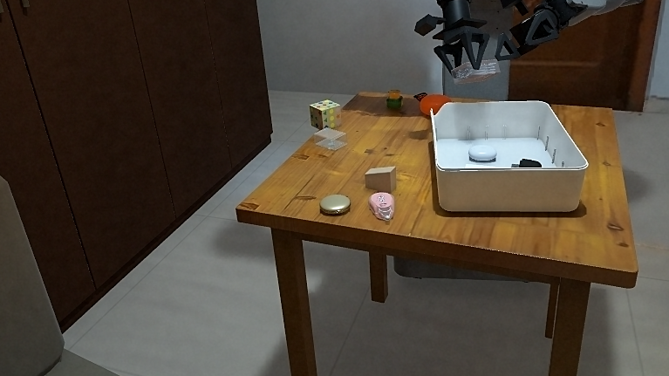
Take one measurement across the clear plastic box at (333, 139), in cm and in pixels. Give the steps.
Real size ≈ 7.8 cm
Edge pixels: (314, 134), (346, 143)
Apparent size = √((346 − 314)² + (143 − 134)²) = 33 px
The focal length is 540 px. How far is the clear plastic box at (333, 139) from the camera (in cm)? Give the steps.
Depth = focal length × real size ÷ apparent size = 540 × 7.8 ÷ 33 = 127.6 cm
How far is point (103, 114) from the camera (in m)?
1.760
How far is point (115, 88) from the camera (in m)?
1.803
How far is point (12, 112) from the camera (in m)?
1.450
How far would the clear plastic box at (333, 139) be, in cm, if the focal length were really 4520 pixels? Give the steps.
Depth = focal length × real size ÷ apparent size = 4520 × 7.8 ÷ 33 = 1068.4 cm
